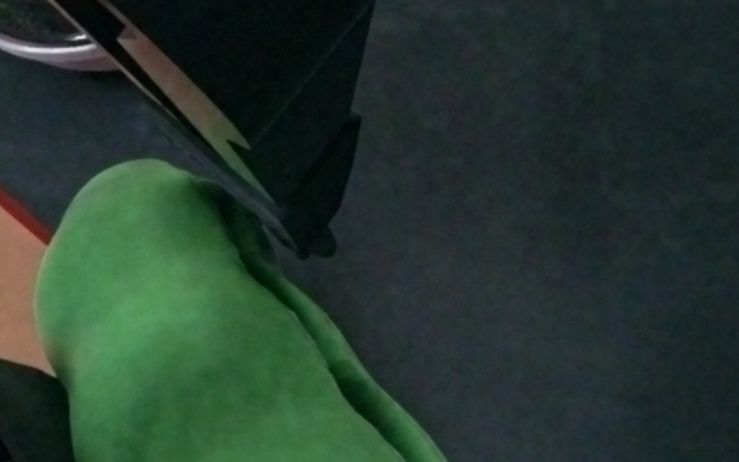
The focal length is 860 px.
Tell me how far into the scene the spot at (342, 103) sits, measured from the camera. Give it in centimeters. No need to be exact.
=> Relative to the camera, the spot at (342, 103) sits at a depth of 8 cm.
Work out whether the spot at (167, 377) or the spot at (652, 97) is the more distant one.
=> Of the spot at (167, 377) and the spot at (652, 97), the one farther from the camera is the spot at (652, 97).
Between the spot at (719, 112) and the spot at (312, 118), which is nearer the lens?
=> Of the spot at (312, 118) and the spot at (719, 112), the lower depth value goes to the spot at (312, 118).
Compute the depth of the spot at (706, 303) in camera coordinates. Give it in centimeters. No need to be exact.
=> The spot at (706, 303) has a depth from the camera of 20 cm.
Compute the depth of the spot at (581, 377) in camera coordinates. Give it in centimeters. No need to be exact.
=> The camera sees the spot at (581, 377) at a depth of 20 cm.
